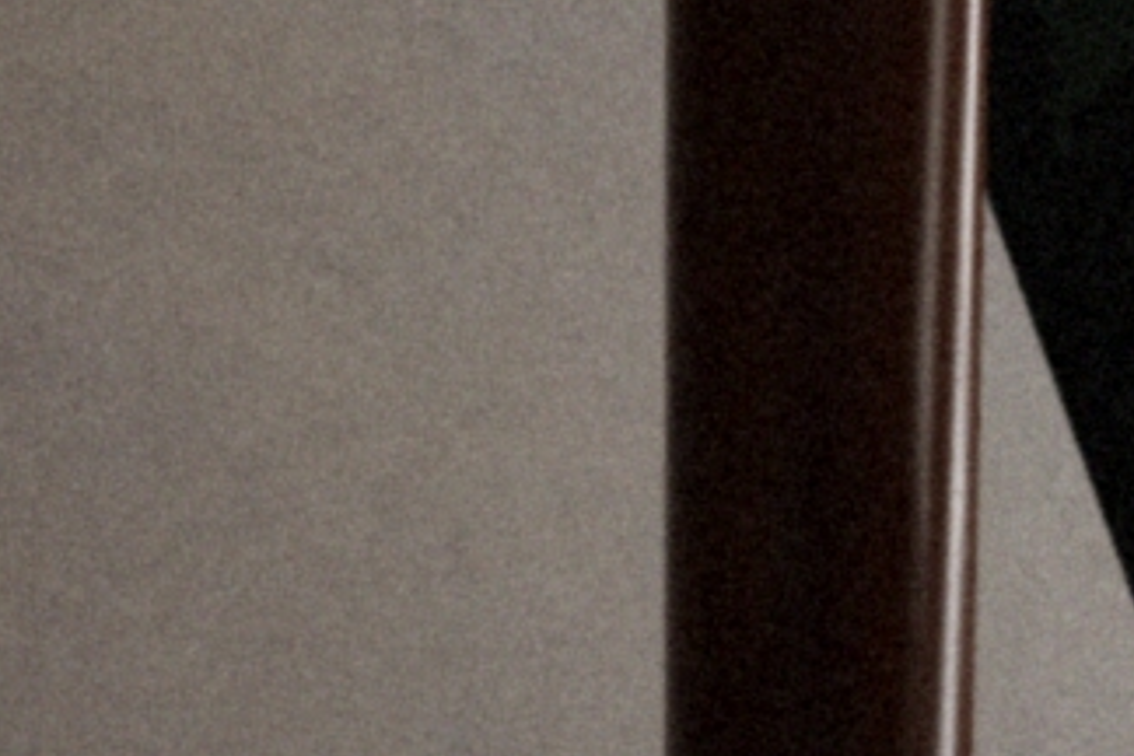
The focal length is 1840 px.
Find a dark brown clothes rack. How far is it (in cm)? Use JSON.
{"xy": [855, 540], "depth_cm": 13.6}
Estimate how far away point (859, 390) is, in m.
0.134
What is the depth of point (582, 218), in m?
1.421
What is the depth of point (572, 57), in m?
1.500
